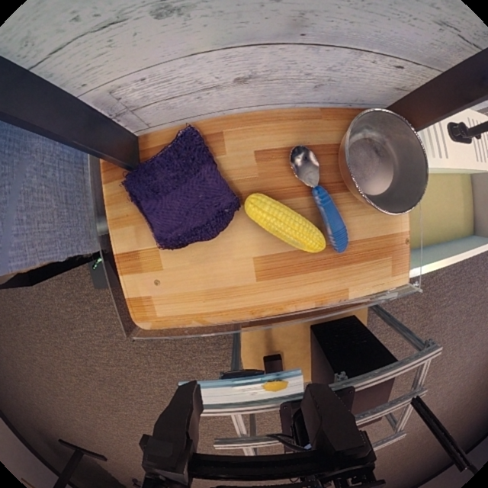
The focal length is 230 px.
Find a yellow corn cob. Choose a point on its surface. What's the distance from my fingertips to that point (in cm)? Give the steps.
Where the fingertips would meet: pixel (256, 401), depth: about 10.2 cm
Yellow corn cob: pixel (289, 223), depth: about 21.4 cm
Ahead = object depth - fingertip depth = 21.4 - 10.2 = 11.2 cm
Right of the fingertips: about 3.7 cm
Down from the fingertips: about -10.6 cm
Straight-line distance = sqrt(ahead^2 + right^2 + down^2) = sqrt(11.2^2 + 3.7^2 + (-10.6)^2) = 15.9 cm
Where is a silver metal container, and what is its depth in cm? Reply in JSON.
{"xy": [383, 164], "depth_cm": 23.3}
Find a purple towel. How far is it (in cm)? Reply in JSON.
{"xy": [165, 181], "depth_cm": 22.1}
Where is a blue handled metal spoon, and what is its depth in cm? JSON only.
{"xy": [302, 161], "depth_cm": 23.3}
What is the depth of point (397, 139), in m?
0.212
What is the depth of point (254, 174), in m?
0.237
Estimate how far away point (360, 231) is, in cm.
24.7
